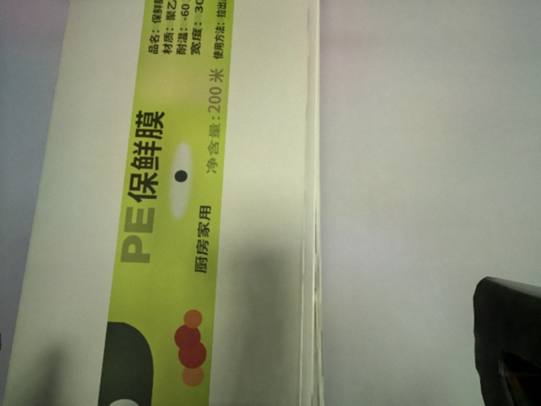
Q1. Measure the gap from the fingertips to the spot at pixel [351, 110]. A rough figure will do. Reply in plain English.
A1. The straight-line distance between the gripper tips and the spot at pixel [351, 110] is 7 inches.

Q2. How far must the arm move sideways so the gripper is aligned with the spot at pixel [470, 66]? A rough figure will do. Reply in plain English.
A2. I need to move sideways to line up with the spot at pixel [470, 66], and the move is 4 inches to the right.

Q3. Would the gripper still be short of the spot at pixel [281, 295] after advancing 0.7 inches in the direction it points?
A3. Yes

Q4. gripper axis vs the spot at pixel [281, 295]: inside 1.3 inches?
A4. Yes

Q5. how far ahead of the gripper tips is the spot at pixel [470, 66] along its axis
A rough figure will do. Reply in plain English.
A5. The forward distance from the fingertips along the tool axis to the spot at pixel [470, 66] is 7 inches.

